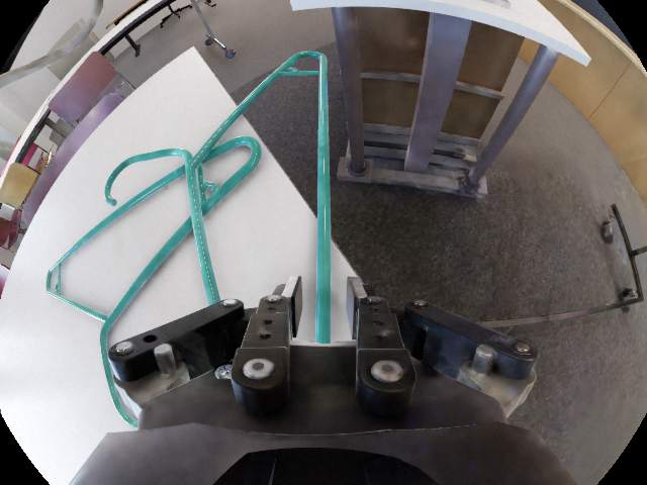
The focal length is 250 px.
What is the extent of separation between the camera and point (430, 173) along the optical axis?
0.902 meters

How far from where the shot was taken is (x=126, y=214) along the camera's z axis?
221mm

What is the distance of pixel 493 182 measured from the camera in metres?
0.909

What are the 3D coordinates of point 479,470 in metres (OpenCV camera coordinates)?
(0.010, 0.015, 0.010)

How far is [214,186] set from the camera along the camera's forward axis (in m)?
0.198

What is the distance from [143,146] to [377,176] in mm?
801

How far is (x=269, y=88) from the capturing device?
1.279 metres

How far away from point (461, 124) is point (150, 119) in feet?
3.239

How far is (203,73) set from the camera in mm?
275

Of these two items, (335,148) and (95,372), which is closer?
(95,372)

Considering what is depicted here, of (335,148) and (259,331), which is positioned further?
(335,148)

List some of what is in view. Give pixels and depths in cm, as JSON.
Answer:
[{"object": "green coat hanger", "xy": [324, 162], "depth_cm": 19.0}, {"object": "clothes rack", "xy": [536, 318], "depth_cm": 59.9}]

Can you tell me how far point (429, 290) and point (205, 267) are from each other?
83.9 centimetres

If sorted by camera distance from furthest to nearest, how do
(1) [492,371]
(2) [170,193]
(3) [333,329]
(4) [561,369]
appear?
(4) [561,369] → (2) [170,193] → (3) [333,329] → (1) [492,371]

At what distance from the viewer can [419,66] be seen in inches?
24.46

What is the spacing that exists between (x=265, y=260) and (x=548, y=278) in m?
1.151

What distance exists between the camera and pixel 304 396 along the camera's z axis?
0.048m

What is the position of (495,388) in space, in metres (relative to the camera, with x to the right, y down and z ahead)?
(0.047, 0.040, 0.049)
